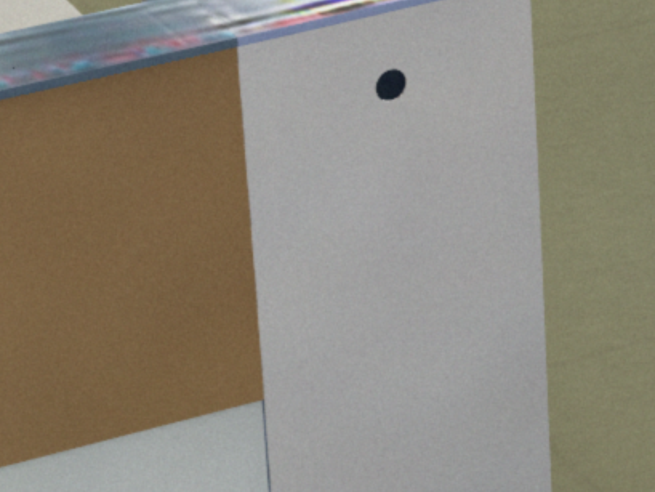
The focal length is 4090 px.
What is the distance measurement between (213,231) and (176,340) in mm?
106

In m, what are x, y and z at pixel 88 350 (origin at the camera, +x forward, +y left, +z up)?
(3.588, 0.209, -0.091)

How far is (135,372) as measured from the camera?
3616mm

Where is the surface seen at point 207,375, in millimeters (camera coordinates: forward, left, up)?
(3648, 107, -116)

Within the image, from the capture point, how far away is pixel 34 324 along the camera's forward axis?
3555 millimetres

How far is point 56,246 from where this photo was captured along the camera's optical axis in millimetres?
3534

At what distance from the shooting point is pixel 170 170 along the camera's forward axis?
11.651 ft

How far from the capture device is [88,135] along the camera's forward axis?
350.5cm

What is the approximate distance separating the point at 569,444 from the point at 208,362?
6.035 feet

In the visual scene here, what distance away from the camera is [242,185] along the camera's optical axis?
358.6 centimetres

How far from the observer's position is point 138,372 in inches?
142.41

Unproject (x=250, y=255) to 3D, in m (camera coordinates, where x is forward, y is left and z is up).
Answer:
(3.618, 0.068, -0.009)

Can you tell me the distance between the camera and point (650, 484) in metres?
5.32

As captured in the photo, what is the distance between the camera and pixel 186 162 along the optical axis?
3555mm

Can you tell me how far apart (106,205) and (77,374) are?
159mm
